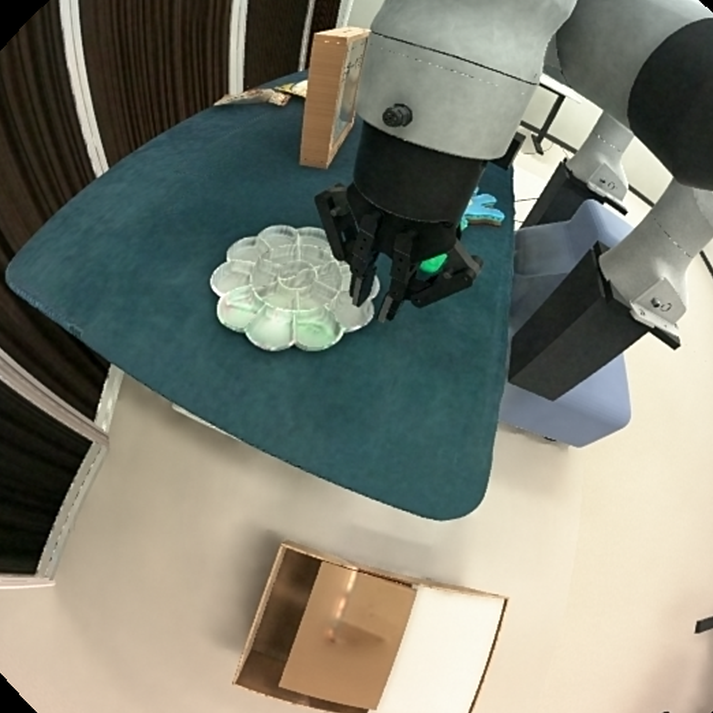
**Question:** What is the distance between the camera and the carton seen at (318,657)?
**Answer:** approximately 0.459 m

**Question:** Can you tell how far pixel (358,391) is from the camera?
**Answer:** approximately 0.296 m

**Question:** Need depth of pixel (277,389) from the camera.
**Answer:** approximately 0.285 m

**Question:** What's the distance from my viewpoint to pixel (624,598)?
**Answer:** approximately 0.738 m

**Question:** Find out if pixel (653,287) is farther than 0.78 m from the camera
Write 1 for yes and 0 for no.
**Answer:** 0

